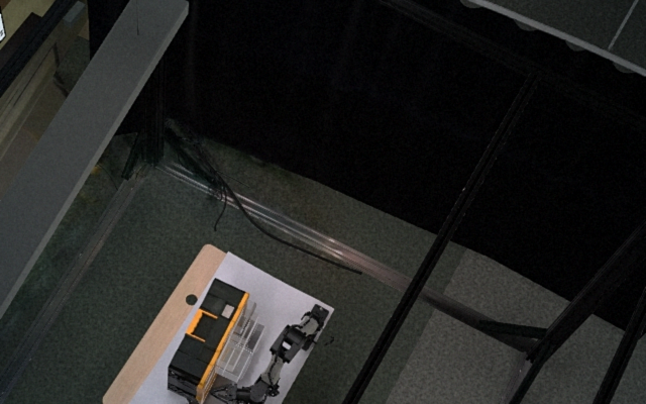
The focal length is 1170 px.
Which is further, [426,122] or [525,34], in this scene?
[426,122]

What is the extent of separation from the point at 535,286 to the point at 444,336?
0.537 meters

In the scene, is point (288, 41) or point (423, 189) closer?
point (288, 41)

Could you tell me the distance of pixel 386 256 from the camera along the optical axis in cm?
559.5

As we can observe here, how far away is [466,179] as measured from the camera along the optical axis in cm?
516.4

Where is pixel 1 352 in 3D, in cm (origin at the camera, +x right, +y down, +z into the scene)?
(-141.7, 66.5, 514.6)

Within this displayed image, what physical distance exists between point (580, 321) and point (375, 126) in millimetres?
1202

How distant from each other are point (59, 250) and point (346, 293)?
134.9cm

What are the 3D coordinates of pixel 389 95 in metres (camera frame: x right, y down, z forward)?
(0.274, -0.442, 4.846)

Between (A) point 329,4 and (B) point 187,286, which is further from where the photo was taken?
(B) point 187,286

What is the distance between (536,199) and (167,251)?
1.723 m

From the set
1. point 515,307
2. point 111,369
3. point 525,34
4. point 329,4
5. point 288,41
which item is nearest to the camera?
point 525,34

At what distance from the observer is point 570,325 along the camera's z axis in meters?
4.958

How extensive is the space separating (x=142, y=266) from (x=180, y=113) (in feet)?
2.583

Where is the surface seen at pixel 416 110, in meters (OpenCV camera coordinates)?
(0.387, -0.379, 4.839)

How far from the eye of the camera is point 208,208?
18.313 ft

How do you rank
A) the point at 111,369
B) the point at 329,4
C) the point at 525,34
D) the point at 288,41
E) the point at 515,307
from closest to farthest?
the point at 525,34 → the point at 329,4 → the point at 288,41 → the point at 111,369 → the point at 515,307

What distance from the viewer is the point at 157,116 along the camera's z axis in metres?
5.244

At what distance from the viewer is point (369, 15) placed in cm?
442.2

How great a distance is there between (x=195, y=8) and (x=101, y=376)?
166.9 cm

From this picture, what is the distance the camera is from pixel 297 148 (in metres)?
5.503

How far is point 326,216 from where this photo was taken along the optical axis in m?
5.645

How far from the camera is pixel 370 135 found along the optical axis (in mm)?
5155
